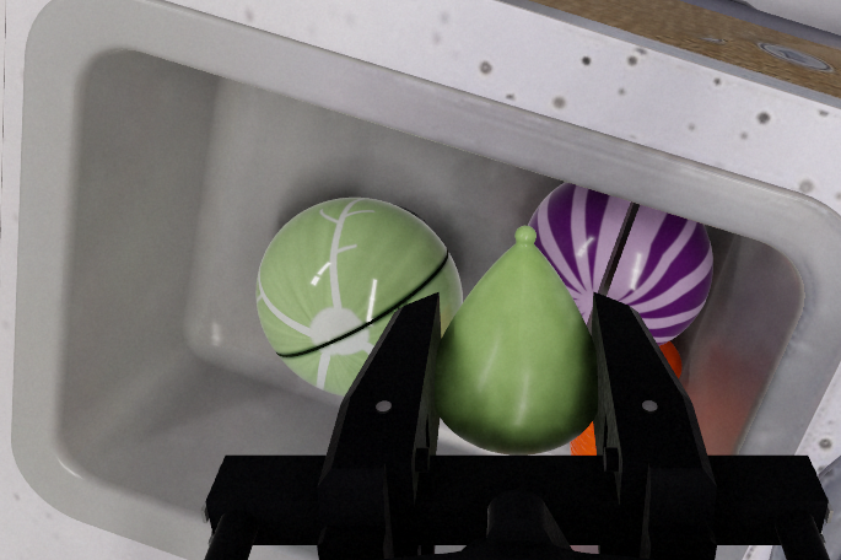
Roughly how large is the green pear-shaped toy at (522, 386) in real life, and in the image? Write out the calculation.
Physical size ≈ 3.4 cm
Edge pixels: (470, 293), (556, 447)
Apparent size = √((556 − 470)² + (447 − 293)²) = 176 px
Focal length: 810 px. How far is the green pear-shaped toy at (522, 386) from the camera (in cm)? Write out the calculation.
Depth = focal length × physical size ÷ apparent size = 810 × 3.4 ÷ 176 = 15.6 cm
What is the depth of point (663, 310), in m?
0.230
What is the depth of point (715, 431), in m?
0.235
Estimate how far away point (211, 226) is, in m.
0.300
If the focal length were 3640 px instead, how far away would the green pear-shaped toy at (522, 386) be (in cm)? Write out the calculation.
Depth = focal length × physical size ÷ apparent size = 3640 × 3.4 ÷ 176 = 70.3 cm
